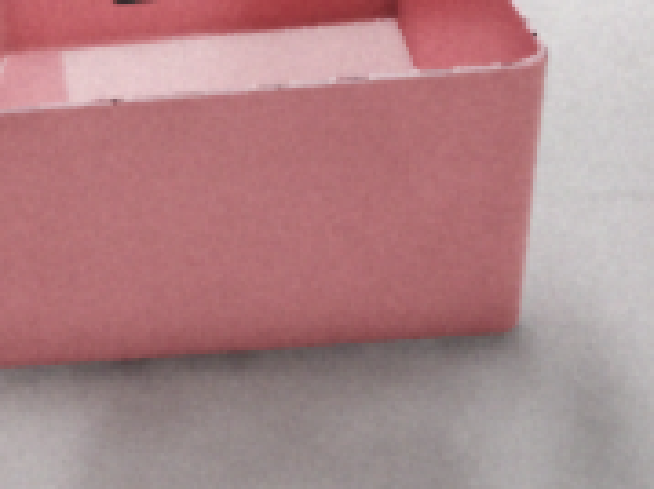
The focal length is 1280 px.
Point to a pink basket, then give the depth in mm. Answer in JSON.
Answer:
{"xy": [191, 133], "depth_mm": 395}

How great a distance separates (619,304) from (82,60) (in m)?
0.343

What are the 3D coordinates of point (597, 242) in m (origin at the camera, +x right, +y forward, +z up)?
(0.100, 0.502, 0.001)

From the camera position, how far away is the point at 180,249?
0.419m

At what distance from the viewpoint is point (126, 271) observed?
0.422 meters

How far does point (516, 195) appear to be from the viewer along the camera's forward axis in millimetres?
420

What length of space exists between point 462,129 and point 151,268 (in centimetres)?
11.0

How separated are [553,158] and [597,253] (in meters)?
0.079

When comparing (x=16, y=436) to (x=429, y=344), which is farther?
(x=429, y=344)

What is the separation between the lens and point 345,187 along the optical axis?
1.350 ft

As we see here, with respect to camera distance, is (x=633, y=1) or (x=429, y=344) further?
(x=633, y=1)

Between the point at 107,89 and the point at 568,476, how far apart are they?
349 millimetres

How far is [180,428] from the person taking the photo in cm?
41.2

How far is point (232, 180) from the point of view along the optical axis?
1.333 feet

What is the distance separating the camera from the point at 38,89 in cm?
65.5

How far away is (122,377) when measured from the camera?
0.437m

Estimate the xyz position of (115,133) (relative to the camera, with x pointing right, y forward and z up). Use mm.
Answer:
(-66, 393, 35)
